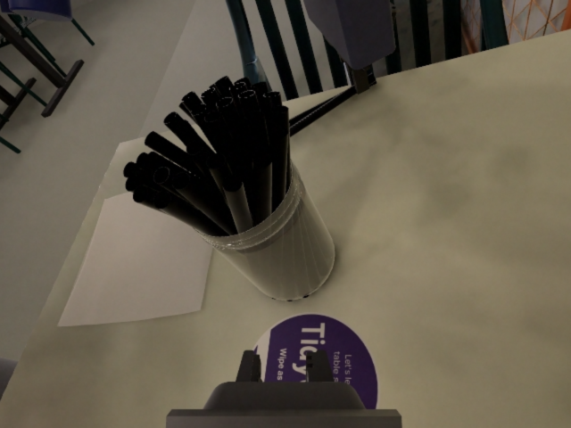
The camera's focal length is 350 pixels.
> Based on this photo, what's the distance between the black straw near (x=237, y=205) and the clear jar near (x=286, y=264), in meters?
Around 0.097 m.
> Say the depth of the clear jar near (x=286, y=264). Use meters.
Around 0.292 m.
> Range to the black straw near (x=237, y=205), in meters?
Around 0.212 m.
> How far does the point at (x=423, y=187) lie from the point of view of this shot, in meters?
Around 0.372 m.
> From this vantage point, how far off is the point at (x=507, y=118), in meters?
Around 0.382 m.
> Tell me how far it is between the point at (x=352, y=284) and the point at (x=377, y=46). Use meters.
Around 0.228 m.
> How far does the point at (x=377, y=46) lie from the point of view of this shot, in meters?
Around 0.334 m.
